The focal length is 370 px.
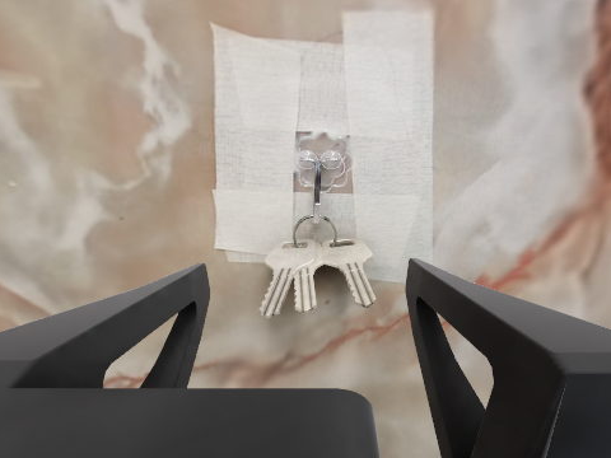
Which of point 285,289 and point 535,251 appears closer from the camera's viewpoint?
point 285,289

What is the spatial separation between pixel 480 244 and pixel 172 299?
137 millimetres

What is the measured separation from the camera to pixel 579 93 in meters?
0.146

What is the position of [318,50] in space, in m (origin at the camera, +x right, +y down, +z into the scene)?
(0.006, -0.070, 0.145)

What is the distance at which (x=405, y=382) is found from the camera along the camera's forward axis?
7.82 inches

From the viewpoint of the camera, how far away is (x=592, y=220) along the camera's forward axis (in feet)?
0.537

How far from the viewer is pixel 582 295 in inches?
6.96

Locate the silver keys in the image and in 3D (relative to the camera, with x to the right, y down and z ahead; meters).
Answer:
(309, 252), at (0.002, 0.010, 0.160)

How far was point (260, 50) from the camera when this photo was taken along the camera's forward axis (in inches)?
5.76

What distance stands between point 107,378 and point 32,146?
12.3cm

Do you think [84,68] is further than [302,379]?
No

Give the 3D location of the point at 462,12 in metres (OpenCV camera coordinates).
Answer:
(0.060, -0.083, 0.138)

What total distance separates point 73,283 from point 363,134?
0.155 m

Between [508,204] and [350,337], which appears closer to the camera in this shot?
[508,204]

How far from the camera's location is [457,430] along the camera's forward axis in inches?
3.69

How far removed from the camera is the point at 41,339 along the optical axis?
6.7cm

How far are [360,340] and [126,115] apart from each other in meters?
0.151

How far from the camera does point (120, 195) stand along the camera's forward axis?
0.169 meters
